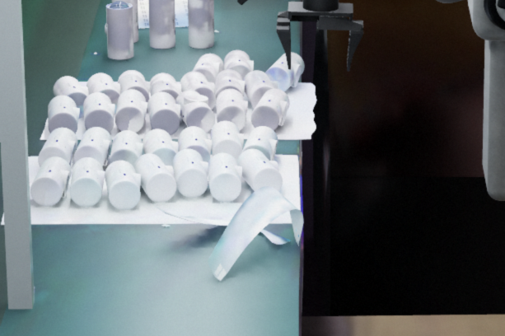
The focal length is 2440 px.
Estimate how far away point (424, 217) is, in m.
4.942
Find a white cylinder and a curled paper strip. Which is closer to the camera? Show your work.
White cylinder: pixel (135, 102), depth ≈ 402.7 cm
Curled paper strip: pixel (259, 212), depth ≈ 345.9 cm
Comparison: 345.9 < 402.7
Answer: curled paper strip
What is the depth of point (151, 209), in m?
3.673
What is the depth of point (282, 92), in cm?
408.6
